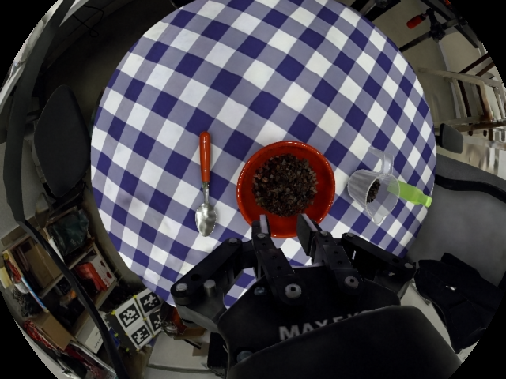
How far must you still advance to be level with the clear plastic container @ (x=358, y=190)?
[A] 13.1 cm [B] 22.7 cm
[A] 13.1 cm
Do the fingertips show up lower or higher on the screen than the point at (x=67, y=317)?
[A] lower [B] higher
[B] higher
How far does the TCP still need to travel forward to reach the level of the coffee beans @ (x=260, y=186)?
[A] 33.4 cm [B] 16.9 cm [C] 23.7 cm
[B] 16.9 cm
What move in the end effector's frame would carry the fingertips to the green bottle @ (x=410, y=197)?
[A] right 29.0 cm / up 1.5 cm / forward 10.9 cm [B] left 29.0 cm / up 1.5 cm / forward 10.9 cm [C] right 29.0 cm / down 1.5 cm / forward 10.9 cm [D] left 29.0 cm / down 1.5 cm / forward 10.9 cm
[C] right 29.0 cm / down 1.5 cm / forward 10.9 cm
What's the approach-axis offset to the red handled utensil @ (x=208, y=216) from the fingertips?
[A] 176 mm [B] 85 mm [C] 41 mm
[A] 176 mm
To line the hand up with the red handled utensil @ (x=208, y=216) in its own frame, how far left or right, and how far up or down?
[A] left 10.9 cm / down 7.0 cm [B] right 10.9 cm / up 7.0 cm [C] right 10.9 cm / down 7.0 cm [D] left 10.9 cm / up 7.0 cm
[A] left 10.9 cm / down 7.0 cm
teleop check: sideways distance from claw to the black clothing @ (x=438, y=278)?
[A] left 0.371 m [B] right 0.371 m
[B] right 0.371 m
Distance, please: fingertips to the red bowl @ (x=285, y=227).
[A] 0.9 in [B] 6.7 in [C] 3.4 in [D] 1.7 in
[B] 6.7 in
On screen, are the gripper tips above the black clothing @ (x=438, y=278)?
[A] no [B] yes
[B] yes
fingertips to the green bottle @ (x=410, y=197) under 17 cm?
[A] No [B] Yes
[A] No
